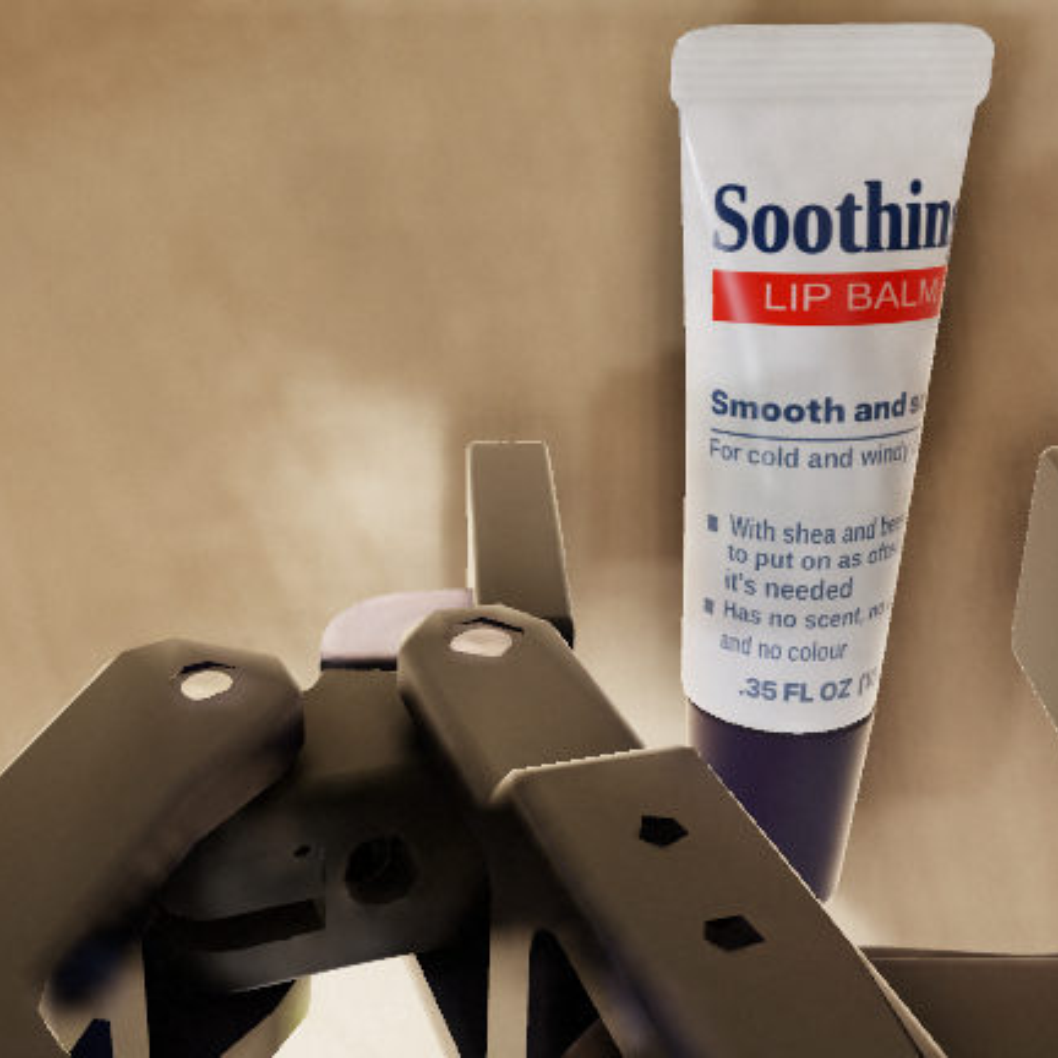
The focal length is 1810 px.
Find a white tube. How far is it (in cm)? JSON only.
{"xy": [767, 175], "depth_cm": 15.7}
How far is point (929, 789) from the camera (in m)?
0.192
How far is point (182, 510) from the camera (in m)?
0.180
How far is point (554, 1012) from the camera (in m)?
0.104
